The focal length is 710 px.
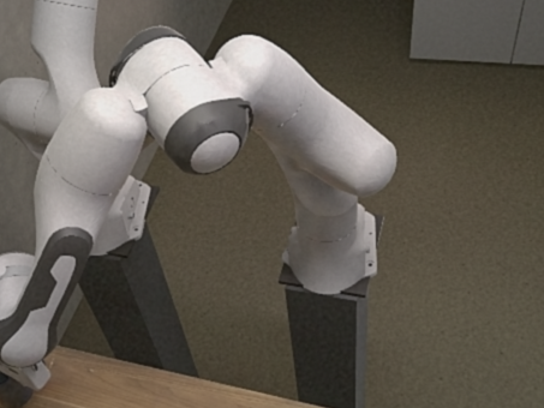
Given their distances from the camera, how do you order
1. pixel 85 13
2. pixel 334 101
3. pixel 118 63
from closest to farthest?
pixel 118 63
pixel 334 101
pixel 85 13

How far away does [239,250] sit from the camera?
259.3cm

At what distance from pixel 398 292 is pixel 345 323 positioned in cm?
101.3

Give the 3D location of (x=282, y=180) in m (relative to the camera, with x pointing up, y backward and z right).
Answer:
(0.089, -2.807, 0.040)

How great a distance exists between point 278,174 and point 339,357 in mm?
1366

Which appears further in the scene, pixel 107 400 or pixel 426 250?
pixel 426 250

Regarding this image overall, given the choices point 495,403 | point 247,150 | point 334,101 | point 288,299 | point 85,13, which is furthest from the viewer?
point 247,150

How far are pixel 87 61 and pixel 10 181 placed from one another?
911 mm

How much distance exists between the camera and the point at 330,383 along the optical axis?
164.6cm

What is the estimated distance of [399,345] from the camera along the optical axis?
2.280m

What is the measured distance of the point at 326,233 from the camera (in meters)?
1.272

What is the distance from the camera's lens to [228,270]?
2.534 m

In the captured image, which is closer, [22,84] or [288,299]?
[22,84]

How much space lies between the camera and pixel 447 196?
2.679 meters

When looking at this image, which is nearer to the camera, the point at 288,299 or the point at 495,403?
the point at 288,299

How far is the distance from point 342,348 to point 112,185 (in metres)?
0.783

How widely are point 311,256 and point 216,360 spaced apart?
1.073 meters

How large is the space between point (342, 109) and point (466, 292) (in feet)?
4.833

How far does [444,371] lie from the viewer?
2.206 meters

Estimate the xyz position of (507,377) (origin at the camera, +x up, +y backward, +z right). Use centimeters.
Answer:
(-51.9, -217.8, 69.8)

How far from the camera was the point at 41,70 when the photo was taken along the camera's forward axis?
6.998ft

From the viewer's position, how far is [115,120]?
852 mm

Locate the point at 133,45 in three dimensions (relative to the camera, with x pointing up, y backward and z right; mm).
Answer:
(204, -922, -178)
